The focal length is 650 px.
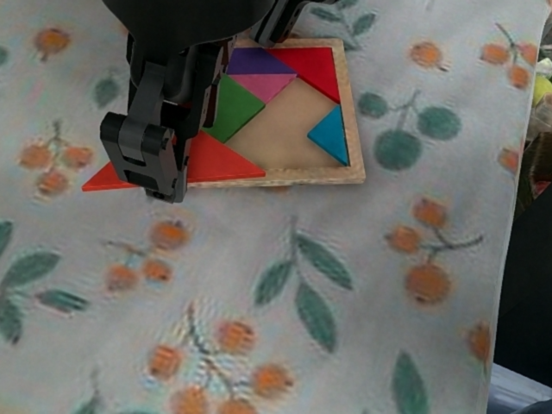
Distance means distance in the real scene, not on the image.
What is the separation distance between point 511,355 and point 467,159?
0.34 m

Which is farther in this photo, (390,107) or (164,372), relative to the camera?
(390,107)

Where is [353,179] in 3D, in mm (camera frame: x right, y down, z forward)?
(51, -18, 430)

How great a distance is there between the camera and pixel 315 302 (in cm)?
39.4

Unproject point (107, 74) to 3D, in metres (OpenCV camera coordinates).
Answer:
(-0.118, -0.093, 0.458)

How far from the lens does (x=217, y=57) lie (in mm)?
274

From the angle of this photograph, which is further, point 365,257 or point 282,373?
point 365,257

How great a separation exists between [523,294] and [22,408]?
1.451 feet

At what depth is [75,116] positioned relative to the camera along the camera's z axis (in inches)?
17.32

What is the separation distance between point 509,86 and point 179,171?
287 millimetres

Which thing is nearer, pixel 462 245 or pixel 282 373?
pixel 282 373

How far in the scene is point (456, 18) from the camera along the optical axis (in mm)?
513

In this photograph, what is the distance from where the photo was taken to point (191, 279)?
0.39 m

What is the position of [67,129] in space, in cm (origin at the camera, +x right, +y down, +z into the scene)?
(-13.9, -5.1, 43.5)

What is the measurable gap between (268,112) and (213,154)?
0.10 meters

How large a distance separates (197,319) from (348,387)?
0.10 m

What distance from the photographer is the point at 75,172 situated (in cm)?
42.0

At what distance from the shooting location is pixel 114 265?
39.4 cm

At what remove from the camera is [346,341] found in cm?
38.5

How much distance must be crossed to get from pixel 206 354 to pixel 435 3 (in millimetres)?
330

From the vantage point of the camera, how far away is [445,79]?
1.586 ft

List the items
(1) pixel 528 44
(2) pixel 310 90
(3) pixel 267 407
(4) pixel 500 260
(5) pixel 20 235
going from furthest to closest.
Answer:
(1) pixel 528 44, (2) pixel 310 90, (4) pixel 500 260, (5) pixel 20 235, (3) pixel 267 407

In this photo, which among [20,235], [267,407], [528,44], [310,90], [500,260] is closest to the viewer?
[267,407]
